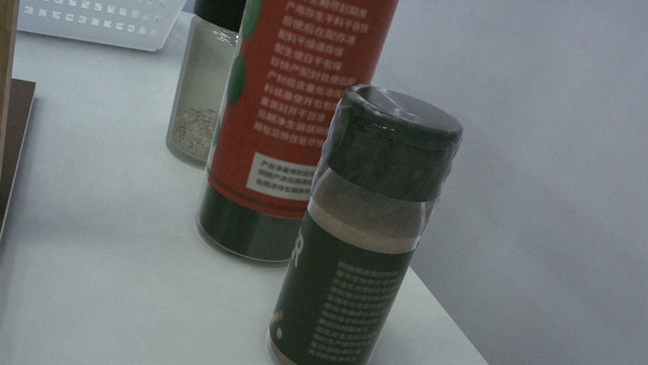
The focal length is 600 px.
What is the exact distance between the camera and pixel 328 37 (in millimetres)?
240

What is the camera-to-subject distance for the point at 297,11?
237 mm

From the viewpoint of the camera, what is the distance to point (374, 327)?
212mm

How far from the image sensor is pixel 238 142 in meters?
0.263

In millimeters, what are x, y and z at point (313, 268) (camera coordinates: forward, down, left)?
(203, 29, 4)

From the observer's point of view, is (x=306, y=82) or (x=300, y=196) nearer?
(x=306, y=82)

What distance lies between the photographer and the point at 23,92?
0.364m

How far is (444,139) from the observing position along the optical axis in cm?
18.4

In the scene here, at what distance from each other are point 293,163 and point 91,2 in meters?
0.349

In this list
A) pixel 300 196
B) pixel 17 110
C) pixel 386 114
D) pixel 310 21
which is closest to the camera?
pixel 386 114

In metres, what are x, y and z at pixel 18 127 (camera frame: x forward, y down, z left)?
(0.319, -0.029, 0.161)

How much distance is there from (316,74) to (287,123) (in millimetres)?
24

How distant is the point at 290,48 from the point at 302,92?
18mm

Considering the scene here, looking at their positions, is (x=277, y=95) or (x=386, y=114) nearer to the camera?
(x=386, y=114)

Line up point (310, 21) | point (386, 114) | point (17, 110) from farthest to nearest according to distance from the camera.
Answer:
point (17, 110) → point (310, 21) → point (386, 114)

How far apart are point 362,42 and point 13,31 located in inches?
5.17

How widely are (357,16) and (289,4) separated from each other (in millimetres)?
27

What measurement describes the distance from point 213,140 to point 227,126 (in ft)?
0.054

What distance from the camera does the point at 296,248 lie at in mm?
212

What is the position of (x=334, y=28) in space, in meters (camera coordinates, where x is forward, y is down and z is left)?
(0.239, -0.061, -0.004)

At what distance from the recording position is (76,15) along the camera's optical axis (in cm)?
51.9

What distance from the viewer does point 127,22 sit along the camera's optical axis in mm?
542

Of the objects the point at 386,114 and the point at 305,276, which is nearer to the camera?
the point at 386,114
